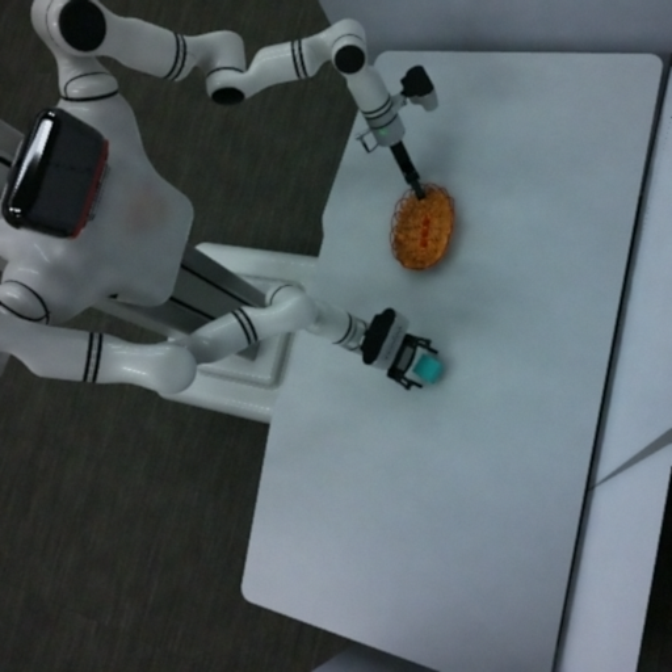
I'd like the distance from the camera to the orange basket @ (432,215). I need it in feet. Its depth is about 4.4 ft.
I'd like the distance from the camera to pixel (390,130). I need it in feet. Its depth is about 3.9 ft.
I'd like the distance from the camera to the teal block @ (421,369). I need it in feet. Its depth is about 4.1 ft.
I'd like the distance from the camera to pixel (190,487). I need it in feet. Its depth is about 7.3 ft.
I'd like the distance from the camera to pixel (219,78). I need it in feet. Its depth is about 3.6 ft.
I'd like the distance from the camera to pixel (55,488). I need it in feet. Its depth is about 7.9 ft.
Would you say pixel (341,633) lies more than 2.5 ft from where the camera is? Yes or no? Yes.
